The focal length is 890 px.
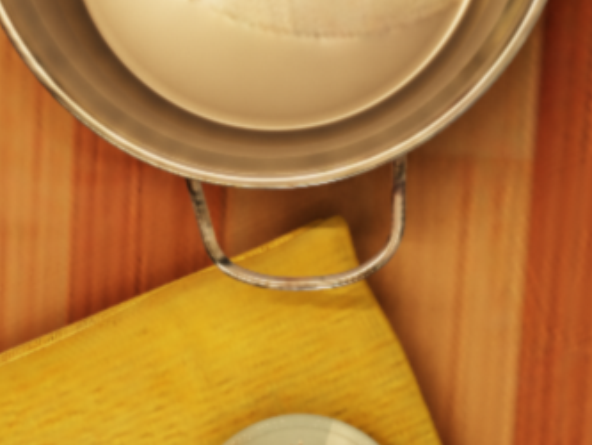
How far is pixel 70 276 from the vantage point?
0.569 feet

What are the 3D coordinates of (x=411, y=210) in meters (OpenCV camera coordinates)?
(0.022, -0.002, 0.172)

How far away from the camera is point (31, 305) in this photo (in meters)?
0.174

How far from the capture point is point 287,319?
162mm

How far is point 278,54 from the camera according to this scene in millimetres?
169

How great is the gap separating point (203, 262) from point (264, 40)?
0.145 feet

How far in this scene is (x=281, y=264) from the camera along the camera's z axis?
0.533ft

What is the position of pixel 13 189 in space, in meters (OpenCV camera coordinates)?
(-0.055, -0.006, 0.172)

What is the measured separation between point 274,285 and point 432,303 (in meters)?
0.040

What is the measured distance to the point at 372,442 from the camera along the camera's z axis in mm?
157

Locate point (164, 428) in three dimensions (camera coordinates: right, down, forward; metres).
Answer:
(-0.024, 0.038, 0.164)

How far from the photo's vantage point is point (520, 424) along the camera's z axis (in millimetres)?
175

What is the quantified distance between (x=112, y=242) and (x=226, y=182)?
0.041m

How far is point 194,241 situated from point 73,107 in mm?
41

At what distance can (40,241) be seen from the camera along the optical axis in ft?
0.567

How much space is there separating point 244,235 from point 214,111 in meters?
0.025

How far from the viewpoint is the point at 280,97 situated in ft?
0.555

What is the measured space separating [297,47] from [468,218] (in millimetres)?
46
